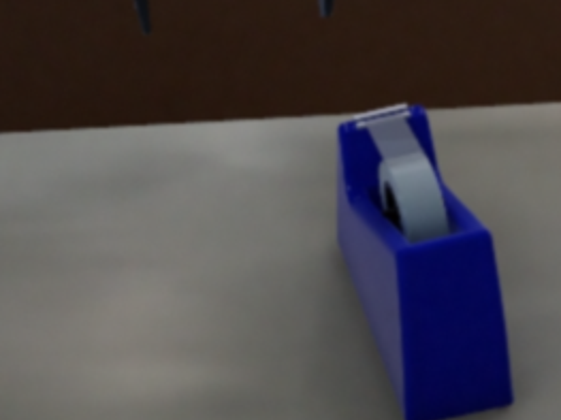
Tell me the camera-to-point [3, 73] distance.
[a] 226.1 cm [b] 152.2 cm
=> a
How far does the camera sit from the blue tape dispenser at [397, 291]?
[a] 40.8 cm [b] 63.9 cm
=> b
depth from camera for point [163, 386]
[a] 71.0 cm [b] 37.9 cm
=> a
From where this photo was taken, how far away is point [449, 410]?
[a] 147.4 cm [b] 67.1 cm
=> b
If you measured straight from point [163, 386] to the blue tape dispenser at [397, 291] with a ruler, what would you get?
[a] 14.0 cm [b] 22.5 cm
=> a
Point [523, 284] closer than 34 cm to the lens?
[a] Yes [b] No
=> b
